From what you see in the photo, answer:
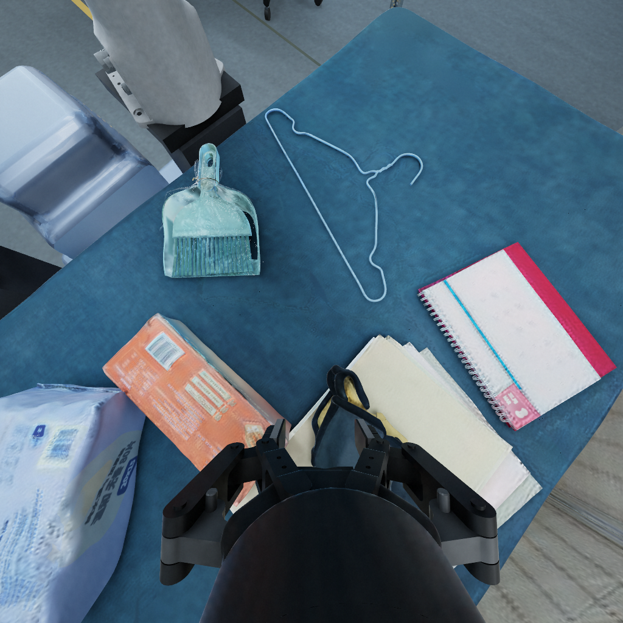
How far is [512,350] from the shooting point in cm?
30.7

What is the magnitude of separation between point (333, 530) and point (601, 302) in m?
0.520

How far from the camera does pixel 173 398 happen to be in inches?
10.28

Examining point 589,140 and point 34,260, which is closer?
point 589,140

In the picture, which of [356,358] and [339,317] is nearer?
[356,358]

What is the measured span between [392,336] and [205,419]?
10.40 inches

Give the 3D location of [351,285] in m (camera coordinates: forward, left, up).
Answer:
(0.344, -0.062, 0.041)

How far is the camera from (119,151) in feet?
1.443

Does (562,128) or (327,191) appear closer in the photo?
(327,191)

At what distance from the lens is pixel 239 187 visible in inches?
14.94

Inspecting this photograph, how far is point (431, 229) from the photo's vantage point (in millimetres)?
362

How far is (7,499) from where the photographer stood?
196mm

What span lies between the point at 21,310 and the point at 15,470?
26.3 centimetres

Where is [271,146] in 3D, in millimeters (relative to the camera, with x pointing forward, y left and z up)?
(396, 70, 291)

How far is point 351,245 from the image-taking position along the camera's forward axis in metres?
0.357

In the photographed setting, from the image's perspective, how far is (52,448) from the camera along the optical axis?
0.206 m

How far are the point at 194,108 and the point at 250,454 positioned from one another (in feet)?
1.650
